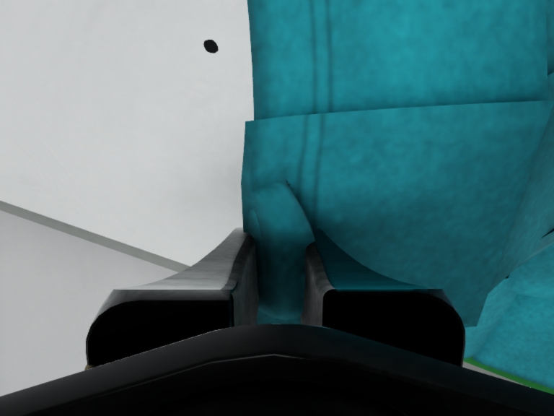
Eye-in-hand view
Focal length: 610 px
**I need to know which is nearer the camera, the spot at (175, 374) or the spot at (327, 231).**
The spot at (175, 374).

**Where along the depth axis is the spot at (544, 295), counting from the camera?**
Approx. 307 millimetres.

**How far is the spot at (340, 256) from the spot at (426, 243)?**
Approx. 43 millimetres.

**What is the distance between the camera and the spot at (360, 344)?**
Approx. 83 millimetres.

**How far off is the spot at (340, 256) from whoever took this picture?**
Approx. 142 millimetres.

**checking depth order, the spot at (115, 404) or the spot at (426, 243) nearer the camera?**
The spot at (115, 404).

